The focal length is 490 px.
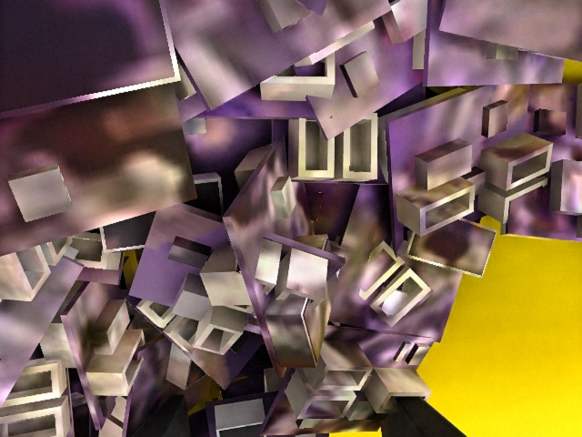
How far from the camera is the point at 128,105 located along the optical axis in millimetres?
50

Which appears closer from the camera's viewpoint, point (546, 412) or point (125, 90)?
point (125, 90)

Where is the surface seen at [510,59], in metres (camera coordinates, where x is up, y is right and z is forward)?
(0.024, 0.034, 0.076)

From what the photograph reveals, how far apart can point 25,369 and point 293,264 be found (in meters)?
0.047

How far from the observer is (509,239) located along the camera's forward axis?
0.109m

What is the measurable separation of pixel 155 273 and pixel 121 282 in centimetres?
2.3

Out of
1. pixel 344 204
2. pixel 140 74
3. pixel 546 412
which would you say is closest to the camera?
pixel 140 74

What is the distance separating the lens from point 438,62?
70 mm

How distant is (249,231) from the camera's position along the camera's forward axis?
6.1cm

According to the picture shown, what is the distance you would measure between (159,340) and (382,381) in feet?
0.140

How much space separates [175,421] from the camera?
98 mm

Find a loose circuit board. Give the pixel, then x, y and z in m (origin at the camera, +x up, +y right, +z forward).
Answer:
(420, 156), at (0.010, 0.020, 0.078)

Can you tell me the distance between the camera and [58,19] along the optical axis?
0.130ft

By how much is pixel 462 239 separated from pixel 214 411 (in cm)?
5.8

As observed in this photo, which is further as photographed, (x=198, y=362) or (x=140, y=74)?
(x=198, y=362)

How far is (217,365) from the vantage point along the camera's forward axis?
0.094m

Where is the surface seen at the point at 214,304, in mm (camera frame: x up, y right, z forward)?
(-11, -10, 65)

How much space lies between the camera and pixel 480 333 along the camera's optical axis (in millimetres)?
123
